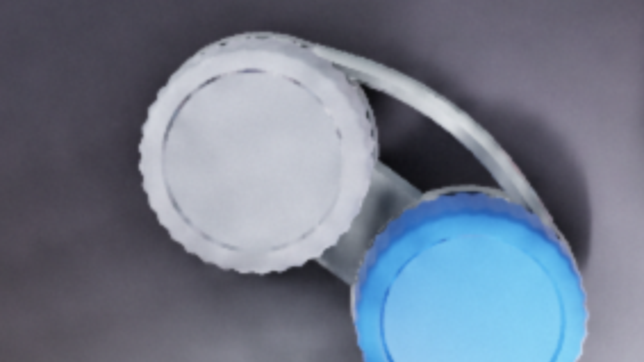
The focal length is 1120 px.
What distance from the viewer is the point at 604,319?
0.505ft

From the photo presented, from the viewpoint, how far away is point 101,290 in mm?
157

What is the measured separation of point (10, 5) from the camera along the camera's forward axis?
151 mm

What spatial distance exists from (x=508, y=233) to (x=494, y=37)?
27 millimetres

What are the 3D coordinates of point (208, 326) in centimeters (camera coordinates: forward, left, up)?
(15.7, 1.6, -2.1)

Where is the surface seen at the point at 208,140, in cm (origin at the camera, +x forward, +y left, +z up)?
(13.8, 1.4, 0.5)

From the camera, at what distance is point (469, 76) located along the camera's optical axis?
0.149 m

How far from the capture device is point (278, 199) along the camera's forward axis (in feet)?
0.457

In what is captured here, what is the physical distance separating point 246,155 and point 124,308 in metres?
0.034

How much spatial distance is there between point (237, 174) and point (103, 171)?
2.5 centimetres

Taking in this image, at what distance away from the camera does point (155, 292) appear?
0.157 metres

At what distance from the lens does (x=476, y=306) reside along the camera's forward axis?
0.460 ft

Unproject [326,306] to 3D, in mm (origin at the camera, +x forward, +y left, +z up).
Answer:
(156, -1, -17)

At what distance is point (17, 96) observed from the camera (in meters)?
0.153

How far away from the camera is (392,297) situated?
0.141 metres

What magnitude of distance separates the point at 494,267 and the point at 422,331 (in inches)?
0.48

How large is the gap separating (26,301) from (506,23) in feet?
0.252

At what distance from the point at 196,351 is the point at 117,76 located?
0.040 meters
